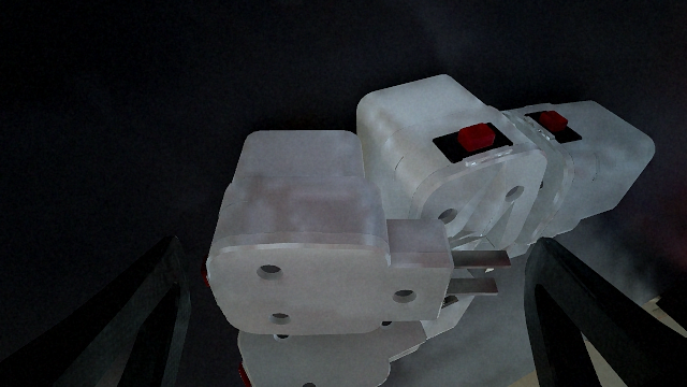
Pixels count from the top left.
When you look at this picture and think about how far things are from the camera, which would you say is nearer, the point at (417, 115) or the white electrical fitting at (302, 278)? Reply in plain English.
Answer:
Comparing the point at (417, 115) and the white electrical fitting at (302, 278), the smaller distance from the camera belongs to the white electrical fitting at (302, 278).
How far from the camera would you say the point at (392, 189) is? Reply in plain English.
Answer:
Relative to the camera, the point at (392, 189) sits at a depth of 12.0 cm.
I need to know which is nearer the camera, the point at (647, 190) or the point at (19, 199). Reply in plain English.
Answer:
The point at (647, 190) and the point at (19, 199) differ in depth, and the closer of them is the point at (19, 199).
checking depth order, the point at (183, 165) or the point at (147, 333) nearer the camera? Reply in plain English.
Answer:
Of the two, the point at (183, 165) and the point at (147, 333), the one nearest the camera is the point at (147, 333).
